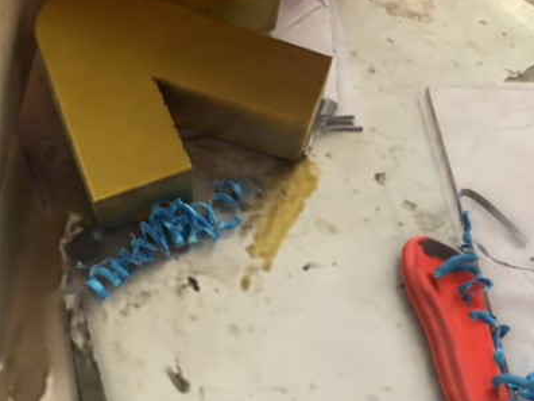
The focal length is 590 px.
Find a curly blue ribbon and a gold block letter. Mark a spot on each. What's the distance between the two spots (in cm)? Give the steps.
Curly blue ribbon: pixel (192, 219), depth ≈ 44.5 cm
Gold block letter: pixel (274, 93), depth ≈ 47.5 cm
Gap in the image plane ≈ 11.9 cm
Depth gap = 47.5 - 44.5 = 3.0 cm
Straight-line distance = √(gap in the image plane² + depth gap²) = √(11.9² + 3.0²) = 12.3 cm
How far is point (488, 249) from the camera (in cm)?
45.5
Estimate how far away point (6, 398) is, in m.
0.390
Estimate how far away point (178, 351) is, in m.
0.410
